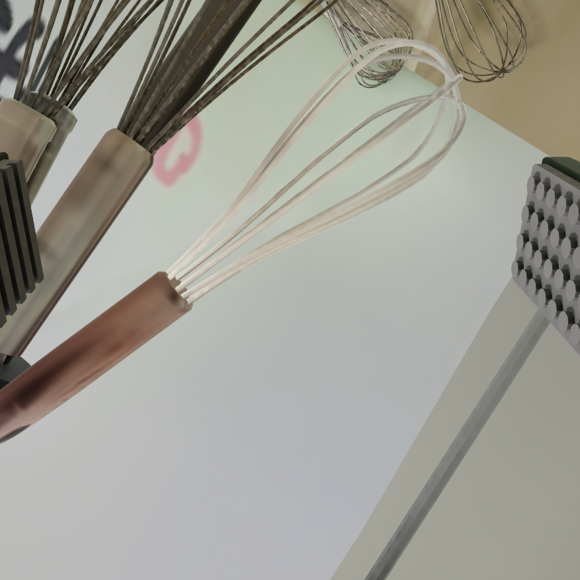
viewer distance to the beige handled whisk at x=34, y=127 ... 23.9 centimetres.
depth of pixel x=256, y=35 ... 21.6 centimetres.
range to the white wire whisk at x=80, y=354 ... 22.2 centimetres.
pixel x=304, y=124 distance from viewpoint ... 21.2 centimetres.
